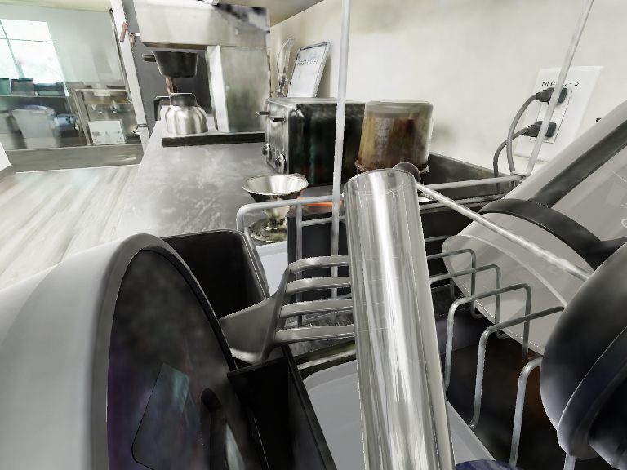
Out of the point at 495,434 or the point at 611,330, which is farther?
the point at 495,434

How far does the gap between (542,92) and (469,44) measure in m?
0.20

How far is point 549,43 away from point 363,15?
52.2 centimetres

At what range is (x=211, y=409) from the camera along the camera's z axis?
65 mm

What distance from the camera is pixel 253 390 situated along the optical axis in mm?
91

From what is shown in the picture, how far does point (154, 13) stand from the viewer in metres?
0.99

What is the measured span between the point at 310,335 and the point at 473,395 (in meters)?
0.24

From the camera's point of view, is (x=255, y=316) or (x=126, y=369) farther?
(x=255, y=316)

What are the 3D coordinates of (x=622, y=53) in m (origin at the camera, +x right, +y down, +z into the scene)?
(0.353, -0.207, 0.351)

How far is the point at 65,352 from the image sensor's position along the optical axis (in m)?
0.02

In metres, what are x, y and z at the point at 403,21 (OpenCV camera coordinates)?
(0.195, -0.461, 0.665)

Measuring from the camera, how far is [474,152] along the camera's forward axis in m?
0.55

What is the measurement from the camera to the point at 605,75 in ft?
1.21

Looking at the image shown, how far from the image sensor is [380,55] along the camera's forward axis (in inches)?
29.72

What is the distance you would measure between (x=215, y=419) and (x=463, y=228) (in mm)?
245

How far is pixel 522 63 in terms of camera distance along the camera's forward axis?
45.4cm

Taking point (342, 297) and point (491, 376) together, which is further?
point (491, 376)
